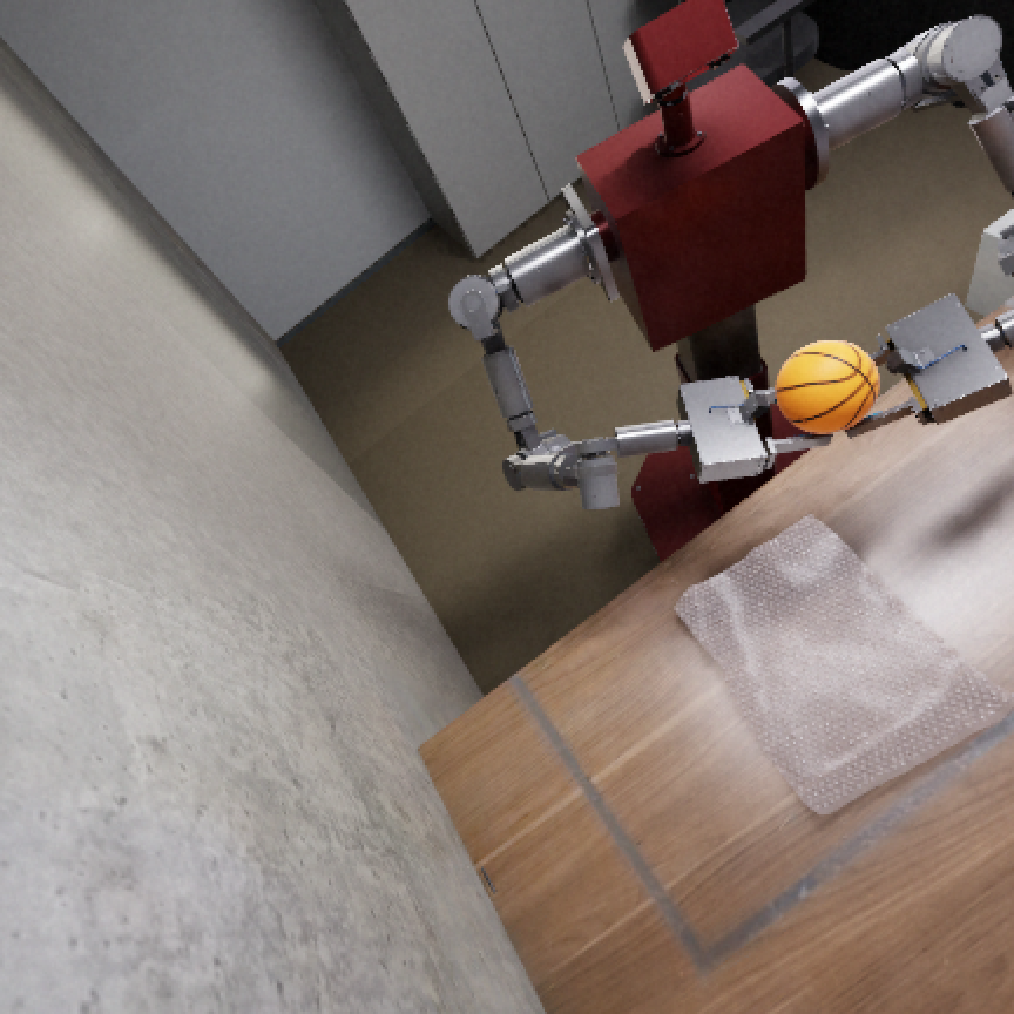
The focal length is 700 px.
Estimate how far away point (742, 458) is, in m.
0.93
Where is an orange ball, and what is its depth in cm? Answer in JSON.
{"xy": [836, 397], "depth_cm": 87.0}
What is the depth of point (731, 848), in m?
0.99
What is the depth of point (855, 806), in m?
0.95
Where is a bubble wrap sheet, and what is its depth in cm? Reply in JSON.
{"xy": [822, 674], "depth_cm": 104.4}
